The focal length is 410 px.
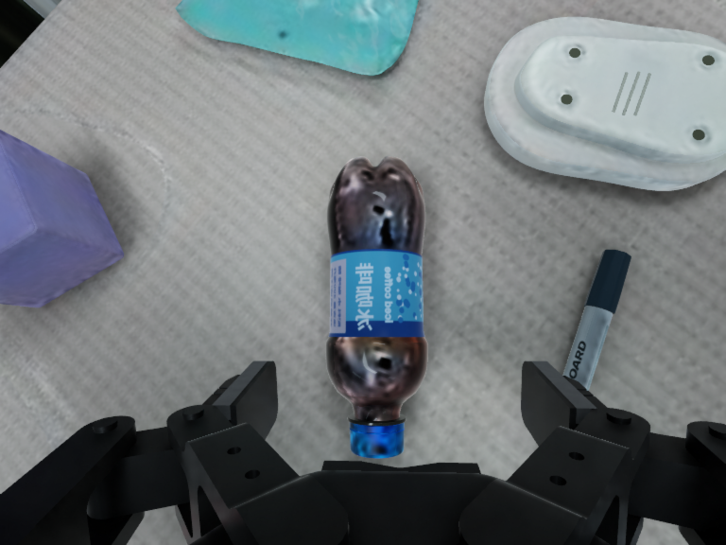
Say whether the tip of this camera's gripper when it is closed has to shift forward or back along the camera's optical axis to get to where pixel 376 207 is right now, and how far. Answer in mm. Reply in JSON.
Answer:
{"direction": "forward", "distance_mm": 60}

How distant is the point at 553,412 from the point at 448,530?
0.063 meters

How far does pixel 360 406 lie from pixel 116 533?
0.132 meters

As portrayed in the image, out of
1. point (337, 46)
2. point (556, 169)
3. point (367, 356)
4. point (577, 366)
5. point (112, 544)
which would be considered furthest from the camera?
point (337, 46)

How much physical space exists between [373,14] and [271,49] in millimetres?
73

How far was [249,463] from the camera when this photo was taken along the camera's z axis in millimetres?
72

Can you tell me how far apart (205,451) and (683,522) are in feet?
0.326

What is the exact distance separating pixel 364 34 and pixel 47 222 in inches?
8.79

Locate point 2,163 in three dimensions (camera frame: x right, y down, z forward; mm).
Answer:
(-190, -57, 216)

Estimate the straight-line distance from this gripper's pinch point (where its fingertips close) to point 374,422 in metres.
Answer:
0.067

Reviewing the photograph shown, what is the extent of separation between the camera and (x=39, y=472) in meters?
0.079

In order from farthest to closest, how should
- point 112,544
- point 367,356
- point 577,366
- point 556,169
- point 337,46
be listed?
point 337,46 > point 556,169 > point 577,366 > point 367,356 > point 112,544

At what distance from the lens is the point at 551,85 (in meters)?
0.241

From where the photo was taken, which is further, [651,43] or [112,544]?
[651,43]

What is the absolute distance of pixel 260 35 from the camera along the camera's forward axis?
28.6 cm

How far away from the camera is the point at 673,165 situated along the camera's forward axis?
23.8cm

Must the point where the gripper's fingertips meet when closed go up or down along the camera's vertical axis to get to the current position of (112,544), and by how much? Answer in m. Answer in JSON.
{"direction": "down", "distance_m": 0.018}

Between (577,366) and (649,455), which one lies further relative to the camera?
(577,366)

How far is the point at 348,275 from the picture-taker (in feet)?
0.691

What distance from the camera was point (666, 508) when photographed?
8.7 cm

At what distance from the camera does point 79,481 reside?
77 mm

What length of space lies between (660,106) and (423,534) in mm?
269

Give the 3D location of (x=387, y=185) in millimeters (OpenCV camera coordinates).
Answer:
(12, -44, 211)

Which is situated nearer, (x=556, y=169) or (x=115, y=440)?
(x=115, y=440)

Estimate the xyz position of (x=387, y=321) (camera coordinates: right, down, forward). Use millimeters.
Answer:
(12, 24, 203)

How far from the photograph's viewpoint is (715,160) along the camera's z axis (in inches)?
9.30

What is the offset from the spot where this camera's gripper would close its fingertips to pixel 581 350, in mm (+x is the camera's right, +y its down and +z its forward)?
(110, 4, 80)
